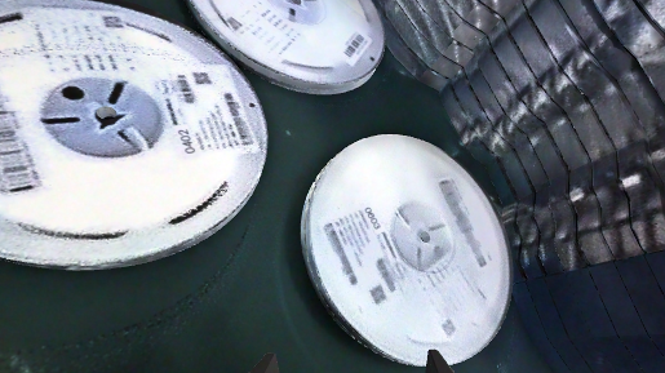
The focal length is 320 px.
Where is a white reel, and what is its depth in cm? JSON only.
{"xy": [434, 301], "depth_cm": 22.1}
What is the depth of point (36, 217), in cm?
15.2
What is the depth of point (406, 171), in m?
0.25
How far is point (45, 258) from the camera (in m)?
0.15
